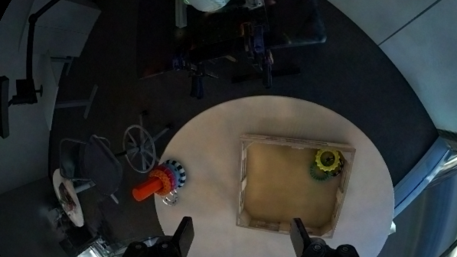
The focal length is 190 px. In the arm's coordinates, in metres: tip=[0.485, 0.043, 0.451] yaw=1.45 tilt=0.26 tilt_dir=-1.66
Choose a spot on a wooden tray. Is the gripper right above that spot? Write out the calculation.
Wooden tray: pixel (282, 194)
Spot straight below the gripper: (278, 141)
Error right in the picture ≈ 0.020 m
Error up in the picture ≈ -0.160 m
Picture right, in the arm's axes = (cos(yaw), sin(yaw)) = (cos(1.45), sin(1.45)) = (0.121, 0.993)
Picture up, in the arm's axes = (-sin(yaw), cos(yaw)) = (-0.993, 0.121)
Move = error right × picture right + error up × picture up = 0.020 × (0.121, 0.993) + (-0.160) × (-0.993, 0.121) = (0.161, 0.001) m
Target = tip + move = (0.485, 0.043) + (0.161, 0.001) = (0.646, 0.044) m
Length of the move = √(0.161² + 0.001²) = 0.161 m
Lined up (within 0.02 m)? 0.161 ≥ 0.02, so no
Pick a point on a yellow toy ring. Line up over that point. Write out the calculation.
Yellow toy ring: pixel (334, 152)
Spot straight below the gripper: (278, 141)
Error right in the picture ≈ 0.156 m
Error up in the picture ≈ -0.018 m
Picture right, in the arm's axes = (cos(yaw), sin(yaw)) = (cos(1.45), sin(1.45)) = (0.121, 0.993)
Picture up, in the arm's axes = (-sin(yaw), cos(yaw)) = (-0.993, 0.121)
Move = error right × picture right + error up × picture up = 0.156 × (0.121, 0.993) + (-0.018) × (-0.993, 0.121) = (0.037, 0.153) m
Target = tip + move = (0.485, 0.043) + (0.037, 0.153) = (0.522, 0.196) m
Length of the move = √(0.037² + 0.153²) = 0.157 m
Lined up already (within 0.02 m)? 0.157 ≥ 0.02, so no
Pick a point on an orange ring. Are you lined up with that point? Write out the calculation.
Orange ring: pixel (162, 177)
Spot straight below the gripper: (278, 141)
Error right in the picture ≈ -0.327 m
Error up in the picture ≈ -0.107 m
Picture right, in the arm's axes = (cos(yaw), sin(yaw)) = (cos(1.45), sin(1.45)) = (0.121, 0.993)
Picture up, in the arm's axes = (-sin(yaw), cos(yaw)) = (-0.993, 0.121)
Move = error right × picture right + error up × picture up = -0.327 × (0.121, 0.993) + (-0.107) × (-0.993, 0.121) = (0.067, -0.338) m
Target = tip + move = (0.485, 0.043) + (0.067, -0.338) = (0.552, -0.295) m
Length of the move = √(0.067² + (-0.338)²) = 0.345 m
Lined up (within 0.02 m)? 0.345 ≥ 0.02, so no
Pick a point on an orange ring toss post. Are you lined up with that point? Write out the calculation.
Orange ring toss post: pixel (154, 185)
Spot straight below the gripper: (278, 141)
Error right in the picture ≈ -0.340 m
Error up in the picture ≈ -0.123 m
Picture right, in the arm's axes = (cos(yaw), sin(yaw)) = (cos(1.45), sin(1.45)) = (0.121, 0.993)
Picture up, in the arm's axes = (-sin(yaw), cos(yaw)) = (-0.993, 0.121)
Move = error right × picture right + error up × picture up = -0.340 × (0.121, 0.993) + (-0.123) × (-0.993, 0.121) = (0.081, -0.353) m
Target = tip + move = (0.485, 0.043) + (0.081, -0.353) = (0.566, -0.310) m
Length of the move = √(0.081² + (-0.353)²) = 0.362 m
Lined up (within 0.02 m)? 0.362 ≥ 0.02, so no
